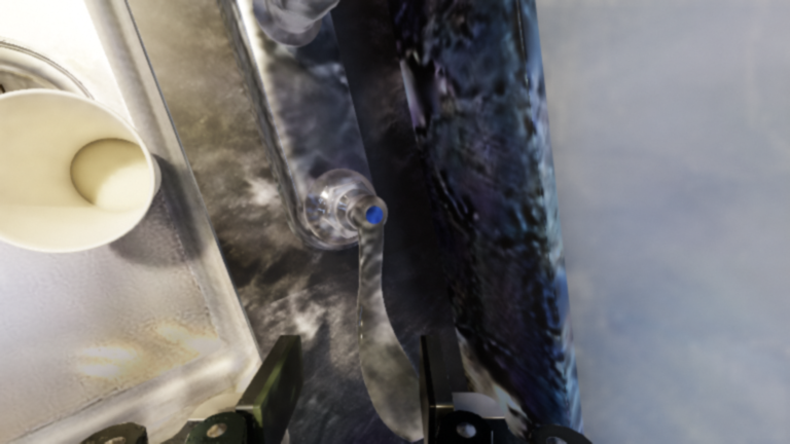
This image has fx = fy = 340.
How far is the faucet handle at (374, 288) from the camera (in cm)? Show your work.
True size ≈ 10.2 cm
Opposite edges: (357, 195), (401, 437)
Size in the image = √((401 − 357)² + (437 − 195)²) = 246 px
Distance = focal length × true size ÷ size in the image = 340 × 10.2 ÷ 246 = 14.1 cm
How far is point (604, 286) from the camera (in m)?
0.168
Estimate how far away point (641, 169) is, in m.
0.137
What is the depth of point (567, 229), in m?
0.176
